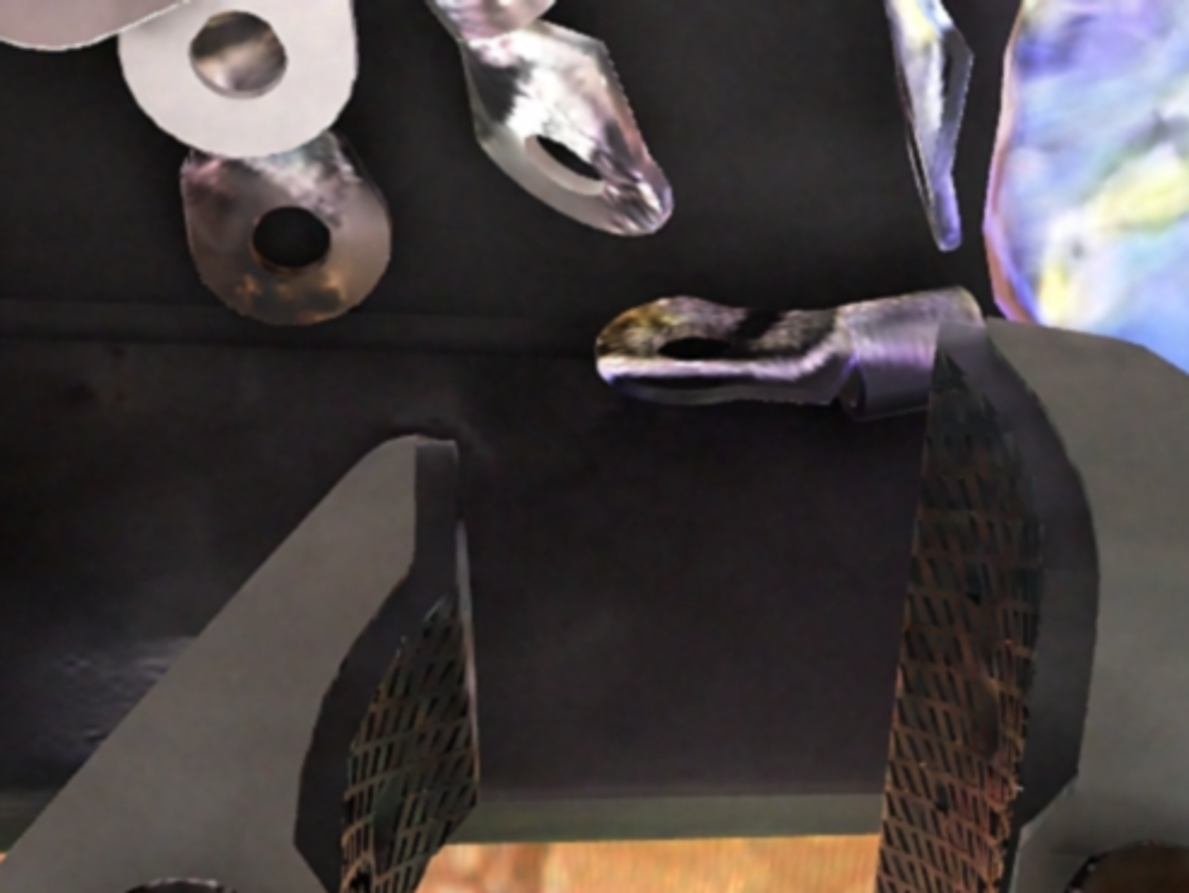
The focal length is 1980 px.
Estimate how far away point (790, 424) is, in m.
0.228
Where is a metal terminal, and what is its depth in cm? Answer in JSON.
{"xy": [222, 265], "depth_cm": 21.7}
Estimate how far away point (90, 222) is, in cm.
21.6
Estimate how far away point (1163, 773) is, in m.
0.088
